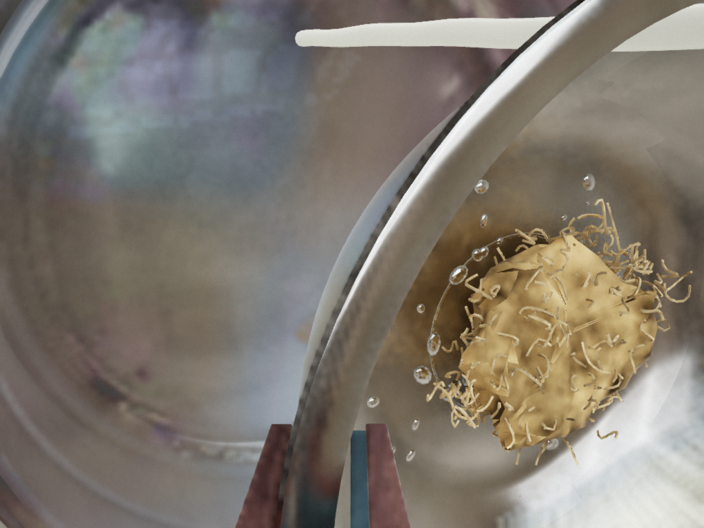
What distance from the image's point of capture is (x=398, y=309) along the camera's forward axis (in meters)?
0.103

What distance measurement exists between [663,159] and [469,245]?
0.069 m

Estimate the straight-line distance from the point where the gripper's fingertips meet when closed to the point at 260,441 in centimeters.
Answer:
25.6

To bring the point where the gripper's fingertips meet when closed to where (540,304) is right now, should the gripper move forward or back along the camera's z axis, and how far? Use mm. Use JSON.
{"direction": "forward", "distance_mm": 44}

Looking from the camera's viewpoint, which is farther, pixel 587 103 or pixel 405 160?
pixel 587 103

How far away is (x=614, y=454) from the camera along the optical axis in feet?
0.789

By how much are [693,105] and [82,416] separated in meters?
0.287

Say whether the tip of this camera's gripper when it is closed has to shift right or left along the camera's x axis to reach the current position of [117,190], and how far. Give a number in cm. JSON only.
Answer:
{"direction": "left", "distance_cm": 10.3}

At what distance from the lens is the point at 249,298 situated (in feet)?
1.161

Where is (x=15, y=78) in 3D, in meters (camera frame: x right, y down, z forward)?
(-0.138, -0.076, 0.275)

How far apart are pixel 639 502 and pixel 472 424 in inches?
3.70

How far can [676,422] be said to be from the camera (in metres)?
0.238

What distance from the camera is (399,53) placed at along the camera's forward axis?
355 millimetres

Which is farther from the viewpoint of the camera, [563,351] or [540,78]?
[563,351]

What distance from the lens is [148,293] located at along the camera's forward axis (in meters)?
0.329

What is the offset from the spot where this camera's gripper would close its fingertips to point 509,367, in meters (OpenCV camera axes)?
(0.046, -0.016, 0.041)

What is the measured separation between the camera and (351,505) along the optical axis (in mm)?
113

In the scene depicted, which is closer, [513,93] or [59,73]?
[513,93]

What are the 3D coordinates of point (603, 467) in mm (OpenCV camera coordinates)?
(90, 72, 239)

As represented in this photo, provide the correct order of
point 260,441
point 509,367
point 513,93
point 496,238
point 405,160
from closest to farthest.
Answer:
point 513,93, point 405,160, point 509,367, point 496,238, point 260,441

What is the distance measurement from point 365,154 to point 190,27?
109 mm

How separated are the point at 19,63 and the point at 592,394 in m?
0.250

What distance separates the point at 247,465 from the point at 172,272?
0.119 meters

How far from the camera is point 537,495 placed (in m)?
0.234

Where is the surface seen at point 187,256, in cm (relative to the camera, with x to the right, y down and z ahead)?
(-8.1, -0.4, 33.3)

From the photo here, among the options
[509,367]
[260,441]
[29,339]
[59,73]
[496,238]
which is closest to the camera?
[509,367]

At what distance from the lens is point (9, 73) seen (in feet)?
0.889
